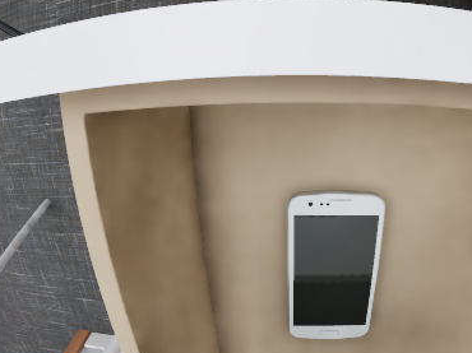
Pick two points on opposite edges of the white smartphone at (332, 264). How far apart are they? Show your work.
Real span ≈ 6.7 cm
Opposite edges: (287, 264), (378, 264)
Span in the image = 378 - 287 = 91 px
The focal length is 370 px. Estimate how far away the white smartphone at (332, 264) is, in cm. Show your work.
Distance from the camera = focal length * real span / span in the image = 370 * 6.7 / 91 = 27.2 cm
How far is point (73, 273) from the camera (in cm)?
87.7
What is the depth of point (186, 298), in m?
0.225
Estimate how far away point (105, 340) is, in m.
0.929
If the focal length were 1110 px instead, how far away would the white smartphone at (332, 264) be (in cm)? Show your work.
Distance from the camera = focal length * real span / span in the image = 1110 * 6.7 / 91 = 81.7 cm
